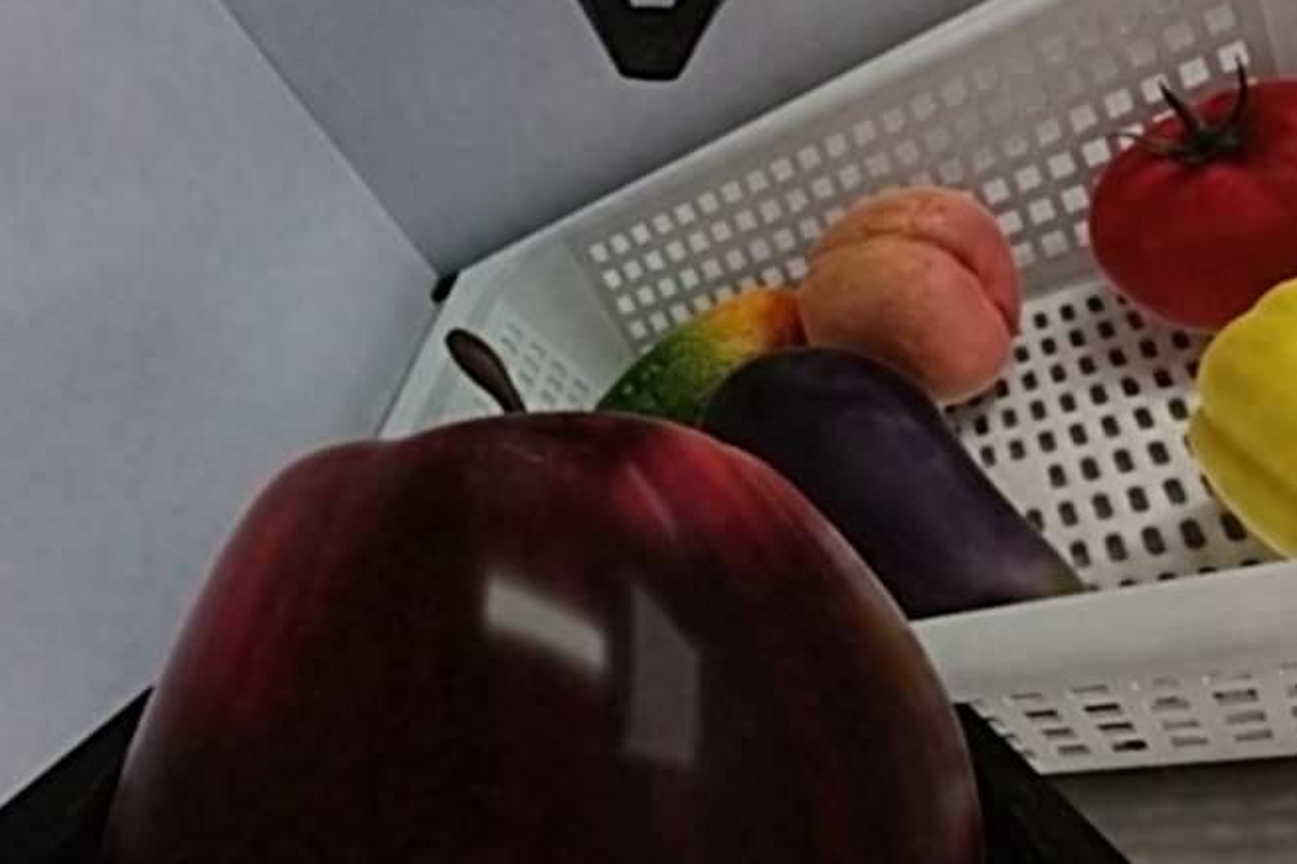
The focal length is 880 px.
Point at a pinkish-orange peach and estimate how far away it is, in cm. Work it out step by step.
Position in the image: (864, 271)
Endpoints: (819, 237), (1017, 331)
Size in pixels = sqrt((1017 - 819)^2 + (331 - 237)^2) = 219 px
Actual size: about 7.8 cm
Depth = focal length * actual size / size in pixels = 880 * 7.8 / 219 = 31.3 cm
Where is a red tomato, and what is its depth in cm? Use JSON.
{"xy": [1209, 190], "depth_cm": 25.7}
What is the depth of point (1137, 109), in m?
0.311
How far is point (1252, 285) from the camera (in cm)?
25.3
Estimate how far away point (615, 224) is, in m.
0.401
